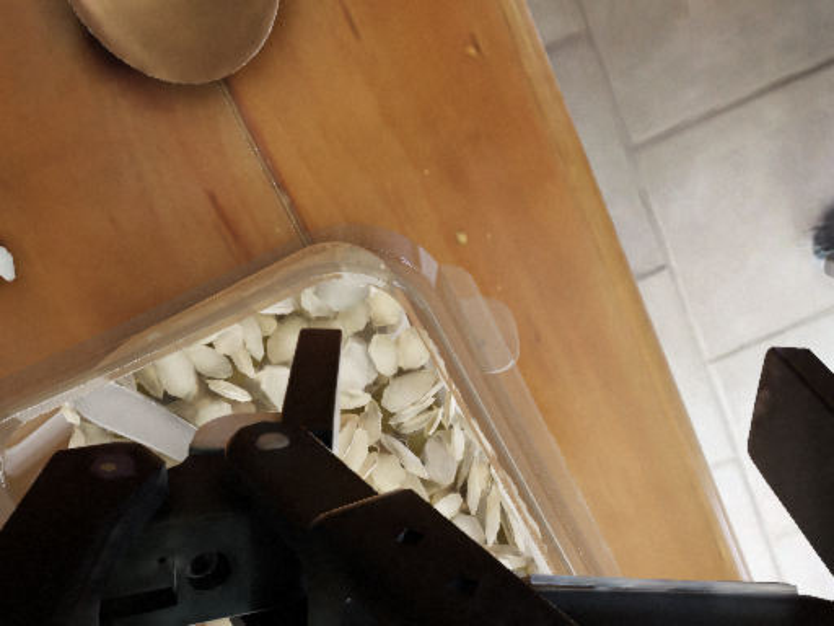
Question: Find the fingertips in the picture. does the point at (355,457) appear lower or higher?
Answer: The point at (355,457) is lower in the picture.

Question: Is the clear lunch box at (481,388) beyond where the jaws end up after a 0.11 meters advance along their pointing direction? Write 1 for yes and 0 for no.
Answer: 0

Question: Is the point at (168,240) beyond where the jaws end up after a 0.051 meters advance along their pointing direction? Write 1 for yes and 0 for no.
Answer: 1

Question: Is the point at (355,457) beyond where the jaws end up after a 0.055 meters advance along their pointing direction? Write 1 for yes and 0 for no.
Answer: 1

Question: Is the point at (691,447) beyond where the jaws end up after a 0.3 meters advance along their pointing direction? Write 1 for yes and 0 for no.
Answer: 0

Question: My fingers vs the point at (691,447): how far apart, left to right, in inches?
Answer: Taken left-right from the claw, the point at (691,447) is located 2.8 inches right.

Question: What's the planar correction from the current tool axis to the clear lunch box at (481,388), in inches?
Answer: In the gripper's own frame, pointing the fingers straight at the clear lunch box at (481,388) calls for a shift of 0.3 inches left and 1.2 inches down.

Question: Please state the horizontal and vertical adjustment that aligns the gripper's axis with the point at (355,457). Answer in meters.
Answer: The sideways and vertical offset from the gripper's axis to the point at (355,457) is 0.039 meters left and 0.065 meters down.

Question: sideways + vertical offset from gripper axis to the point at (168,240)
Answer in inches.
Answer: The alignment correction needed for the point at (168,240) in the gripper's own frame is 3.7 inches left and 0.5 inches down.

